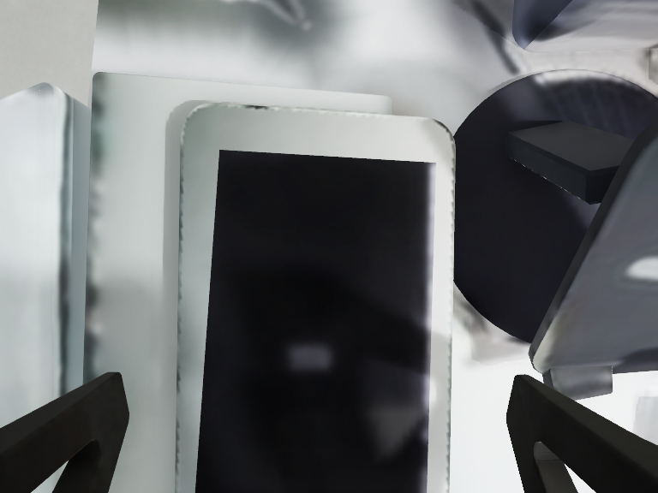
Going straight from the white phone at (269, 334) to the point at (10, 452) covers 6 cm.
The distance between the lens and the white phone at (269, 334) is 12 cm.
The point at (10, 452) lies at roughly 7 cm from the camera.
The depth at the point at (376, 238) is 12 cm.
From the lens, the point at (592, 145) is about 13 cm away.
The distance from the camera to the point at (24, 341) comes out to 13 cm.
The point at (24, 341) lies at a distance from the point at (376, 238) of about 10 cm.
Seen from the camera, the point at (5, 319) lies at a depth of 13 cm.
